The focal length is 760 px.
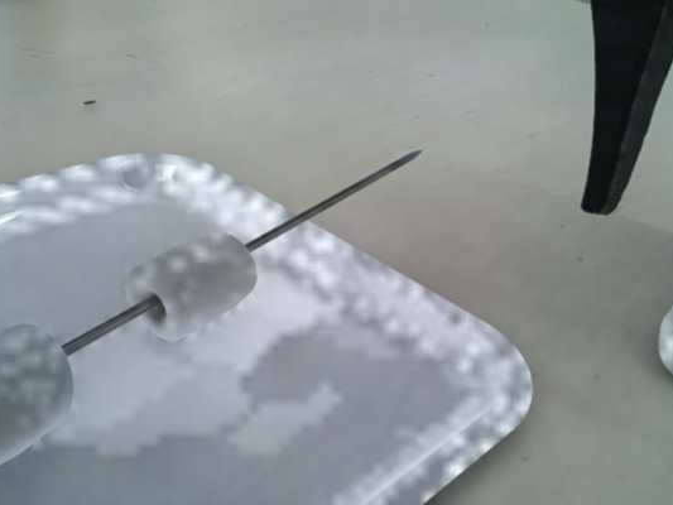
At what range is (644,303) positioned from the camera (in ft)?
0.876

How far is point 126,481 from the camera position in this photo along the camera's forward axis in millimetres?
172

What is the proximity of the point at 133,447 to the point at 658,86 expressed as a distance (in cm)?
17.6

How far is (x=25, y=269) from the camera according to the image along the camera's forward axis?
0.800ft

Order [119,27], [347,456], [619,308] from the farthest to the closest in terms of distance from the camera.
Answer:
[119,27], [619,308], [347,456]

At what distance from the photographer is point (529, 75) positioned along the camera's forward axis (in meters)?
0.502

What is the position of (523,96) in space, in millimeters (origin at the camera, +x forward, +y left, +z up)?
(461, -114, 95)

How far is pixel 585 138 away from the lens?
407 mm

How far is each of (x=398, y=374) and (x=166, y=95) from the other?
0.827 ft

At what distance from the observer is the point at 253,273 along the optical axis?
0.183 meters

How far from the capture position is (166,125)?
0.371 meters

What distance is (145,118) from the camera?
37.8 centimetres

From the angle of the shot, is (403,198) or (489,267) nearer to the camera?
(489,267)

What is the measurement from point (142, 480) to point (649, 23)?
0.169 metres

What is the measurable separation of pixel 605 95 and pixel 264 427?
0.126 metres

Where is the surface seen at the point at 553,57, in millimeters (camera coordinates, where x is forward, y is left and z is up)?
(546, -157, 141)

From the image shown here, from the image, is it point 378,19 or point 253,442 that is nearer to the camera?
point 253,442
